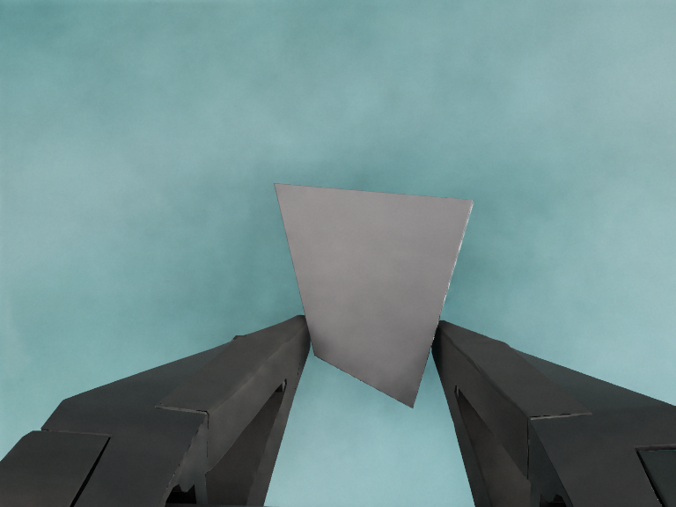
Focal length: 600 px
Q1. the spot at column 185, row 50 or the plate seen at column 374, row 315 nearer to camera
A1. the plate seen at column 374, row 315

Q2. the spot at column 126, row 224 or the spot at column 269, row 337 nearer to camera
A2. the spot at column 269, row 337

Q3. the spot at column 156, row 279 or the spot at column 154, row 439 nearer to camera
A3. the spot at column 154, row 439

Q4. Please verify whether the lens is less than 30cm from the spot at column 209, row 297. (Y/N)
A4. Y

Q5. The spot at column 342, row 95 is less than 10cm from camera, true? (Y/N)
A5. N

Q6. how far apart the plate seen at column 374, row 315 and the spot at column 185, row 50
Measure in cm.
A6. 15.0cm

